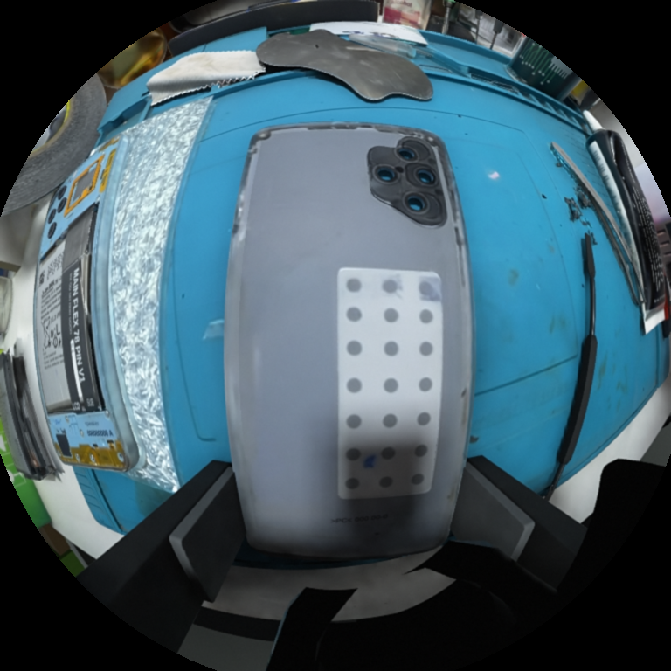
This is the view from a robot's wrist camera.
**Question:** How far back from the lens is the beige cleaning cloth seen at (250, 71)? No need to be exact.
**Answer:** 7 cm

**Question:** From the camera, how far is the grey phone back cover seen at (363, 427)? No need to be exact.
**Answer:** 6 cm

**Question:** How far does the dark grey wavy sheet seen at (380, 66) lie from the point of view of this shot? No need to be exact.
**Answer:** 7 cm

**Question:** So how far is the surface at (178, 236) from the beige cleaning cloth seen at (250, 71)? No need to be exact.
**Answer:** 10 cm

